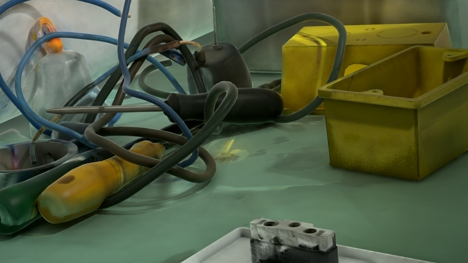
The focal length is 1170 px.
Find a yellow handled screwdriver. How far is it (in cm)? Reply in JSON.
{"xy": [102, 181], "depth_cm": 62.2}
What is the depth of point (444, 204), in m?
0.592
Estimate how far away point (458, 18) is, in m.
0.801
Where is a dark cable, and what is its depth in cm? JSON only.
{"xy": [330, 21], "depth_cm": 75.8}
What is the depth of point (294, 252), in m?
0.499
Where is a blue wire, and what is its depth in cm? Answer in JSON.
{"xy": [166, 108], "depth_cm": 64.1}
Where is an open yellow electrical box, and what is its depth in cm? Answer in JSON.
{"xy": [415, 119], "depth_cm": 61.6}
